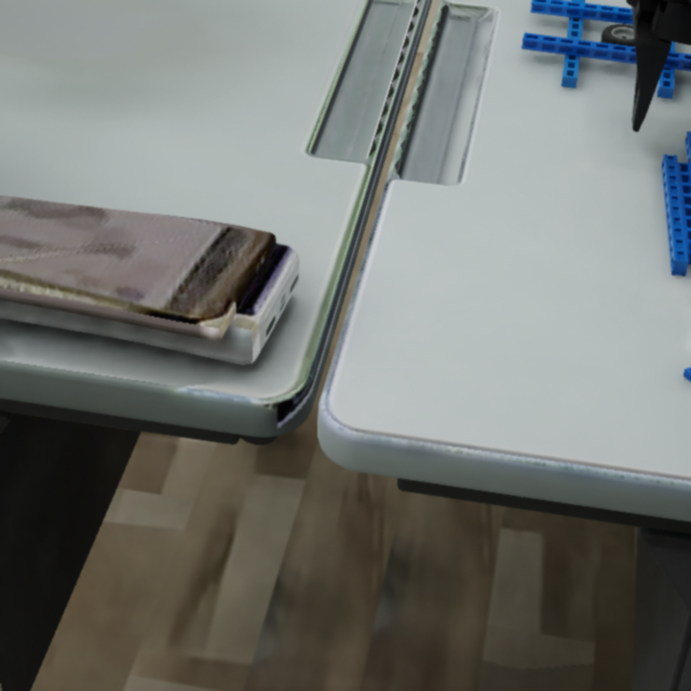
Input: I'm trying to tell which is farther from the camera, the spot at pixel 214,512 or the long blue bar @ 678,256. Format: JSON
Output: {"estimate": "spot at pixel 214,512"}
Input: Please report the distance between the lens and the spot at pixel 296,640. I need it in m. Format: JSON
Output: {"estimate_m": 1.39}
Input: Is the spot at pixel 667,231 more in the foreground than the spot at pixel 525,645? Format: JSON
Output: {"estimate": true}
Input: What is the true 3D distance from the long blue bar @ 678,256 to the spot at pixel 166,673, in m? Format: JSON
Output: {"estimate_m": 0.75}
